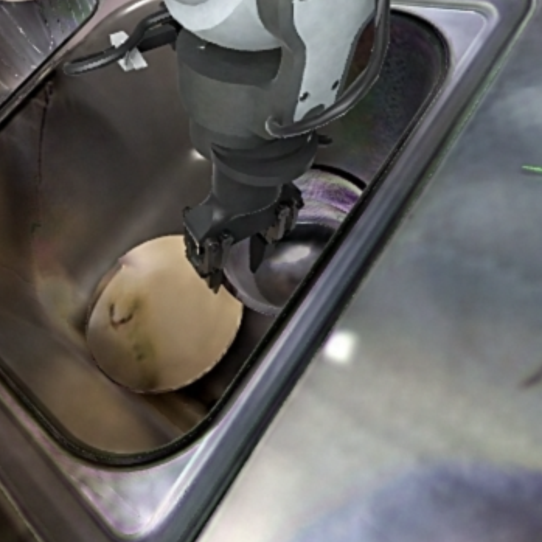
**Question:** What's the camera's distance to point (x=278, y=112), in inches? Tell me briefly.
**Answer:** 7.8 inches.

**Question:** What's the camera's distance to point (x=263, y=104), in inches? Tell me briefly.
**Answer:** 8.1 inches.

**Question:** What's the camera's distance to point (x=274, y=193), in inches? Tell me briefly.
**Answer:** 11.5 inches.

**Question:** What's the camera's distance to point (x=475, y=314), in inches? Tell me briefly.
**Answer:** 8.0 inches.

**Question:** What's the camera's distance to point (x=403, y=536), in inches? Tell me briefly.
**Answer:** 6.7 inches.

